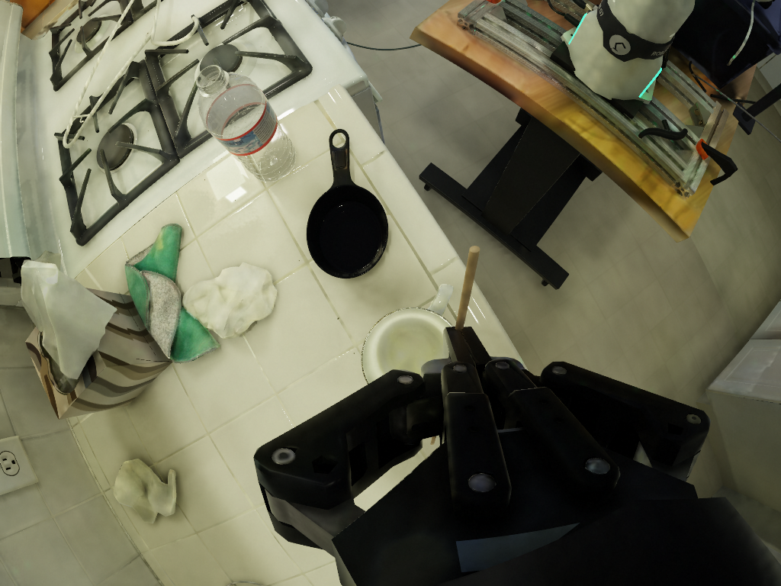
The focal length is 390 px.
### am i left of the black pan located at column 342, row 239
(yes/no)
no

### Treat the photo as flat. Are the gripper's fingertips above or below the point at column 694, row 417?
above

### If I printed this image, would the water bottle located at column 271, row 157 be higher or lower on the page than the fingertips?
higher

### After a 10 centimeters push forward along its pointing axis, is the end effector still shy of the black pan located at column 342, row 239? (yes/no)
yes

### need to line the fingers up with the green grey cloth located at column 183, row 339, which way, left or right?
left

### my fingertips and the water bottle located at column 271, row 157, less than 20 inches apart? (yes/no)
yes

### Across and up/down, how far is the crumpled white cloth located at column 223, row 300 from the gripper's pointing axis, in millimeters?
left: 221 millimeters; down: 62 millimeters

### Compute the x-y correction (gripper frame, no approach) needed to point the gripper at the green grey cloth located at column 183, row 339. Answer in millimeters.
left: 279 millimeters; down: 108 millimeters

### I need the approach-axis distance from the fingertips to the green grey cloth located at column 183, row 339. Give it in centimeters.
approx. 24.7 centimeters

